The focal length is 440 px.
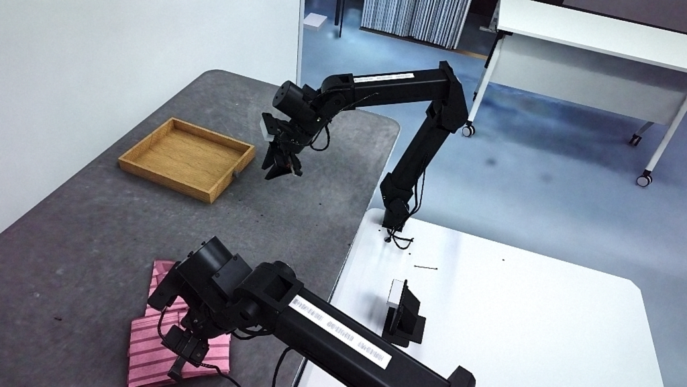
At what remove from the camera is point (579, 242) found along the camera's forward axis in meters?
2.282

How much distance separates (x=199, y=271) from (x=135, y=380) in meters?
0.428

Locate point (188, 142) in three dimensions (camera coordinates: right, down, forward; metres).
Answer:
(-0.469, -0.154, 1.322)

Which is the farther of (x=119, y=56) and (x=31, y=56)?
(x=119, y=56)

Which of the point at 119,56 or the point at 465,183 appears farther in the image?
the point at 465,183

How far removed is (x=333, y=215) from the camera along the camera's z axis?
118.1 cm

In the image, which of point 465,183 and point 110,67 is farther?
point 465,183

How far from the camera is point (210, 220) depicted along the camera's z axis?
1.118 meters

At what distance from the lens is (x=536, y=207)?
8.010 ft

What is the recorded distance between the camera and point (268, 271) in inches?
19.59

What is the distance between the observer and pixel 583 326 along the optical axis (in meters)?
0.999

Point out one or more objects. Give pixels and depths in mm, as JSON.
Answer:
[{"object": "box", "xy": [216, 166], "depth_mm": 1261}]

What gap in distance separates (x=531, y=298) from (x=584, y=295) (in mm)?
139

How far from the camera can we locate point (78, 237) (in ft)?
3.385

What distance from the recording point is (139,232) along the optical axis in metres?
1.063

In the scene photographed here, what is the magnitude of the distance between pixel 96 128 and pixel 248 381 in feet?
2.708

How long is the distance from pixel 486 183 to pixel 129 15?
2.007 metres

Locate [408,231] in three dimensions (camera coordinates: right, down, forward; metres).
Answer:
(0.172, 0.101, 1.162)
